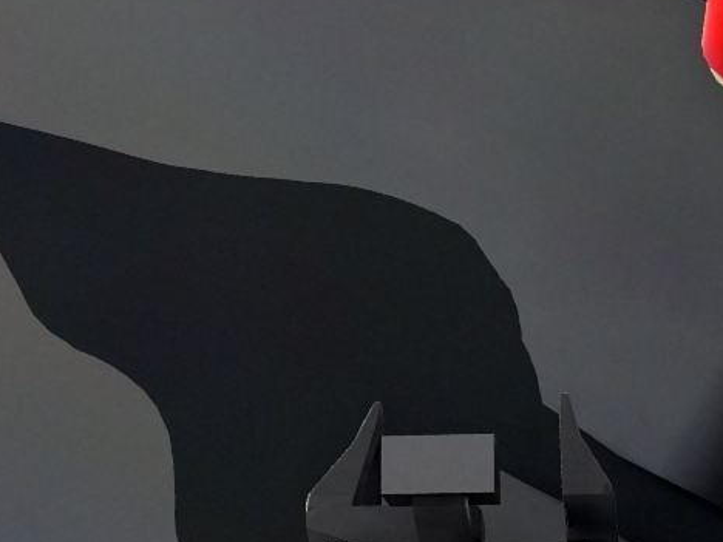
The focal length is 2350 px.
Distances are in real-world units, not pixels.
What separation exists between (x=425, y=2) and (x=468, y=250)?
14.6 cm

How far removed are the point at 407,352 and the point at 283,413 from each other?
6.7cm

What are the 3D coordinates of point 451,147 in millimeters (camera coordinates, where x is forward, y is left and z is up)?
(1187, -46, 62)

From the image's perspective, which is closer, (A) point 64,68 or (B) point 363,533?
(B) point 363,533

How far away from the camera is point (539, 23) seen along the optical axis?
1.216 metres

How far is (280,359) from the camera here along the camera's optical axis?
3.746 ft

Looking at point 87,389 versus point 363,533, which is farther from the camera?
point 87,389

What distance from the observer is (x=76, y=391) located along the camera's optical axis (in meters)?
1.140

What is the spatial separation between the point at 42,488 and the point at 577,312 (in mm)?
272

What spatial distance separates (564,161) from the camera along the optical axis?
1180 mm

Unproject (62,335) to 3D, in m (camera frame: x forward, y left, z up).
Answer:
(1.153, 0.147, -0.032)

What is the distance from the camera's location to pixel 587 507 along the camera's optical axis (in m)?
0.941

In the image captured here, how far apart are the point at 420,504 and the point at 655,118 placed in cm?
37.6

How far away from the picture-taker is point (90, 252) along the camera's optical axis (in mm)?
1172

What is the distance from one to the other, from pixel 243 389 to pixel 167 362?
41 millimetres

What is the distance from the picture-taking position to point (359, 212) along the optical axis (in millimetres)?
1174

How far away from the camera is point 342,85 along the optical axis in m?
1.205

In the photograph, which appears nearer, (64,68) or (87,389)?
(87,389)

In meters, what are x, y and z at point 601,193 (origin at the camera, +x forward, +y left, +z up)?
(1.172, -0.119, 0.038)

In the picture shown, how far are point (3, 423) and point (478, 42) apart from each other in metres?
0.313

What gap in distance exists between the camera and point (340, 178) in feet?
3.882

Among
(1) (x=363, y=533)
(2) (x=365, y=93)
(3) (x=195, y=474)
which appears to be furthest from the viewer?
(2) (x=365, y=93)

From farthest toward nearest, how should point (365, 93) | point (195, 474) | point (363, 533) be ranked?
point (365, 93), point (195, 474), point (363, 533)
